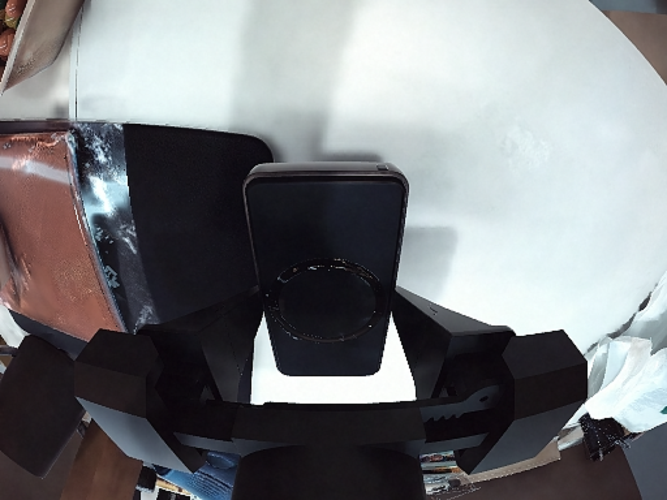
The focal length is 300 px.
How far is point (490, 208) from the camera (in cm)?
17.2
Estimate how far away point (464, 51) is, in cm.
12.1
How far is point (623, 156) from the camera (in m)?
0.14
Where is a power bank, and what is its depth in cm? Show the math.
Position in the image: (331, 279)
Opposite edges: (255, 268), (398, 268)
Span in the image = 398 - 255 = 143 px
Physical span ≈ 6.8 cm
Distance from the camera = focal length · physical span / span in the image = 300 · 6.8 / 143 = 14.3 cm
